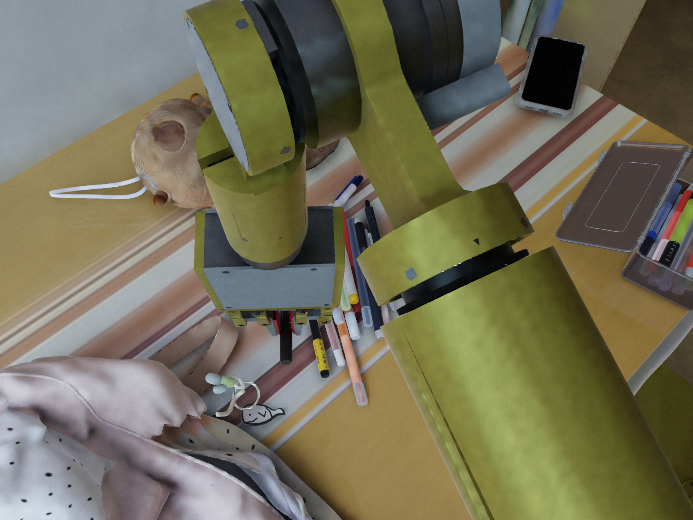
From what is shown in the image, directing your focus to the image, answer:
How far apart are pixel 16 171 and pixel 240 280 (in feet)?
2.033

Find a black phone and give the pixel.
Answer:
[552, 75]

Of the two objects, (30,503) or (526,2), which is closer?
(30,503)

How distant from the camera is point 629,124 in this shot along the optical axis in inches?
32.05

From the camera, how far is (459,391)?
0.615 feet

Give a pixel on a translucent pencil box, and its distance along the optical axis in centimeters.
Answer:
[618,208], 69.8 centimeters

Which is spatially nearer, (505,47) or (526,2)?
(505,47)

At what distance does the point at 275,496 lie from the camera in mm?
489

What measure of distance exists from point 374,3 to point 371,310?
44.8 centimetres

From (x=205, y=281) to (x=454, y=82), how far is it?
0.207 metres

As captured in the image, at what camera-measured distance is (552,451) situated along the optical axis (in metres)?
0.178

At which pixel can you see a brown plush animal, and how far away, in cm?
(174, 132), 66.5 cm

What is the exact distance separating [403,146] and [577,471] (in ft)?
0.374

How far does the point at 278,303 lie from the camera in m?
0.425

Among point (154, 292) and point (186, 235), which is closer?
point (154, 292)

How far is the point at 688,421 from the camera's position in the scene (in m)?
1.078

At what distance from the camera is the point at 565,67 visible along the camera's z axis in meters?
0.859

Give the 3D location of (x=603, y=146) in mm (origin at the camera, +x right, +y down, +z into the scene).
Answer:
(322, -142, 790)

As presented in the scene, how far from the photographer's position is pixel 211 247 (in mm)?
357

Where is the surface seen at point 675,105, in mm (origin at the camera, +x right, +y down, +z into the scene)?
(1017, -477, 1971)
